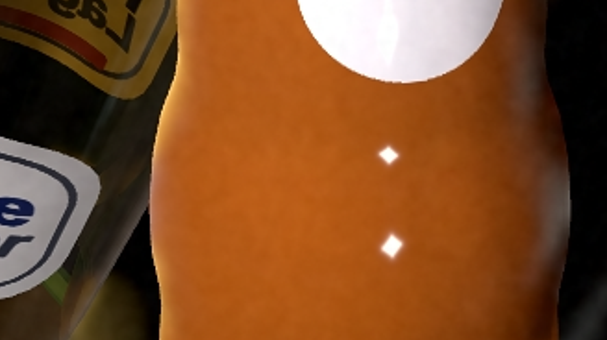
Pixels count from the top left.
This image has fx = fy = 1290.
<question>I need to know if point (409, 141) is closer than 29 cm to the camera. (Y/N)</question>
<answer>Y</answer>
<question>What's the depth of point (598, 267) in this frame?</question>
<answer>The camera is 18.4 cm from point (598, 267).</answer>
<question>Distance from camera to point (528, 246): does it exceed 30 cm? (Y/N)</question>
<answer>N</answer>
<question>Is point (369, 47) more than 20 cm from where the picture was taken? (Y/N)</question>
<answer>N</answer>
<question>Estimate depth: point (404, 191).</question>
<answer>13.3 cm.</answer>
